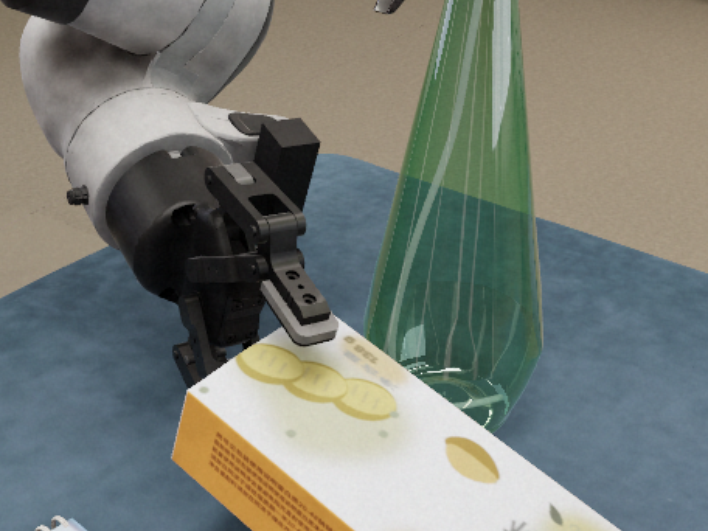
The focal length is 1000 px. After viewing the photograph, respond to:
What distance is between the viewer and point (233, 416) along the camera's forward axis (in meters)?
0.424

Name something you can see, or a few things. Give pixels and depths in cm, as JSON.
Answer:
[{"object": "green spray bottle", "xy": [469, 260], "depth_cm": 51.0}]

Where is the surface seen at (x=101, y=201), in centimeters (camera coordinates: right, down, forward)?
(-13.9, -3.5, 53.9)

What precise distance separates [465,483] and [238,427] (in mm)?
99

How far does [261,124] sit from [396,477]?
22.9cm

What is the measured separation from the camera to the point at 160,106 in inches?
21.71

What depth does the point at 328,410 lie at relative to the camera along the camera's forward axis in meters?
0.441

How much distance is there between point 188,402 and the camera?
0.431 meters

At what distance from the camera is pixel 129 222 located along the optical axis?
1.700 feet

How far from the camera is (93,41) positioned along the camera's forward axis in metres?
0.590

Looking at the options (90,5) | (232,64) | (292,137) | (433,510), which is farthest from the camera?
(232,64)

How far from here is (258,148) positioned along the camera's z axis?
0.570m

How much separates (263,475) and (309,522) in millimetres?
27

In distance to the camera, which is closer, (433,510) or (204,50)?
(433,510)

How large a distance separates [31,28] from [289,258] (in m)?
0.283

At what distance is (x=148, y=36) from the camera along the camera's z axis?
553 millimetres

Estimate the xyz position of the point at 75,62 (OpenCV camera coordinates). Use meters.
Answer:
(-0.165, -0.120, 0.579)

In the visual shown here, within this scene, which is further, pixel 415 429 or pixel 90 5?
pixel 90 5
